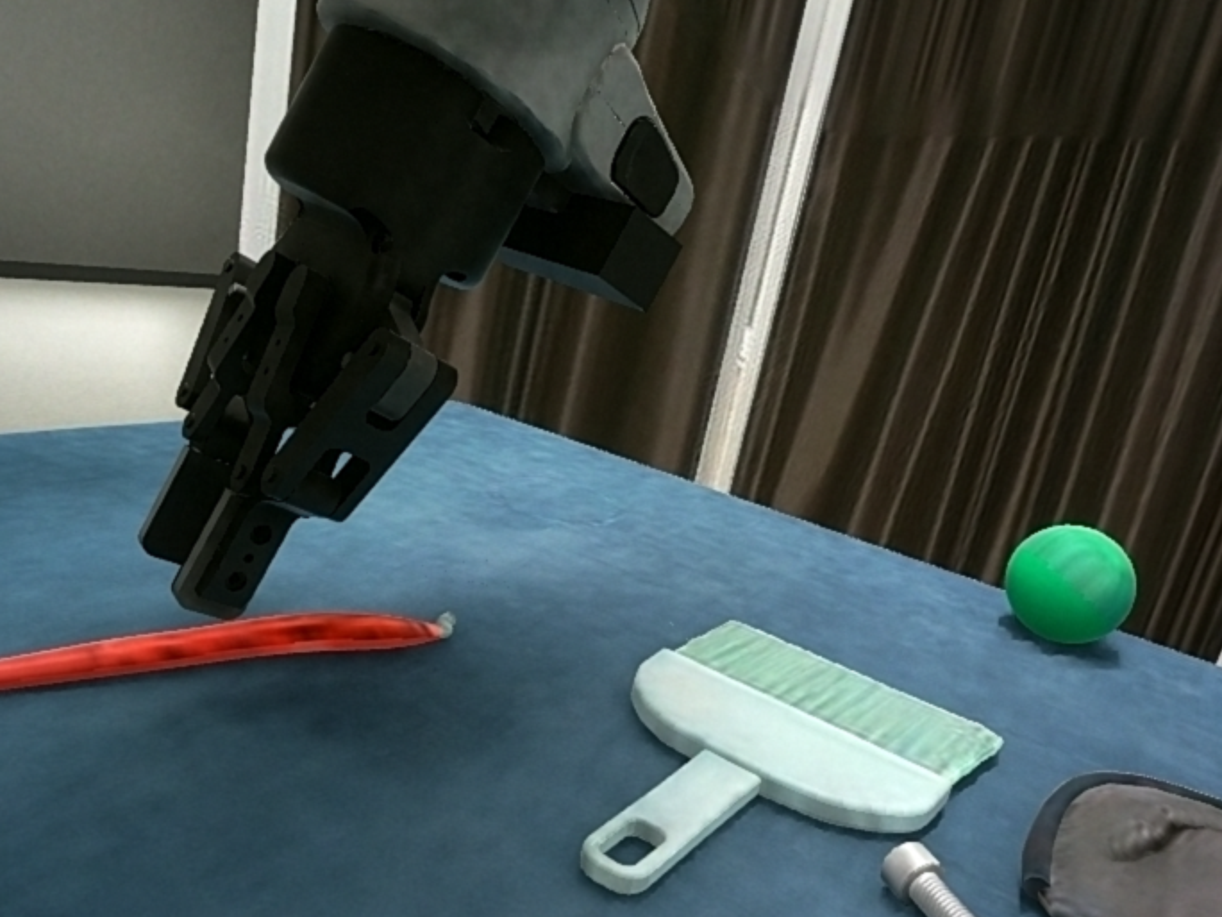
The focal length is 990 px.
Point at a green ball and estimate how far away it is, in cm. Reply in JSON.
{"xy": [1092, 592], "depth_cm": 50.0}
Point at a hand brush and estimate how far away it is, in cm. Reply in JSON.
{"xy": [847, 755], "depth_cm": 34.2}
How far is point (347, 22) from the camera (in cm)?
28.9
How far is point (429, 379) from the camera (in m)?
0.27
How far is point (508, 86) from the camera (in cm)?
27.4
